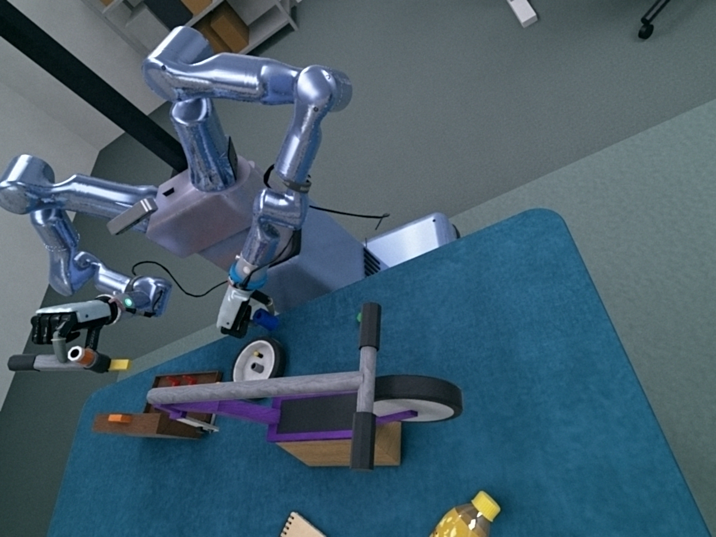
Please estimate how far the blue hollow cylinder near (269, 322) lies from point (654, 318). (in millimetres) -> 1145 mm
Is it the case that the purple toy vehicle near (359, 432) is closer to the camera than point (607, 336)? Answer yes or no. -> Yes
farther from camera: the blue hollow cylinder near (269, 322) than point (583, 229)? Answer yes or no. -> No
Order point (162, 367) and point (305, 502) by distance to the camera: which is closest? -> Point (305, 502)
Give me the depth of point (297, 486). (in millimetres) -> 821 mm
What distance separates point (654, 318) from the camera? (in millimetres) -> 1369 mm
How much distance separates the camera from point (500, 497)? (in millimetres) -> 640 mm
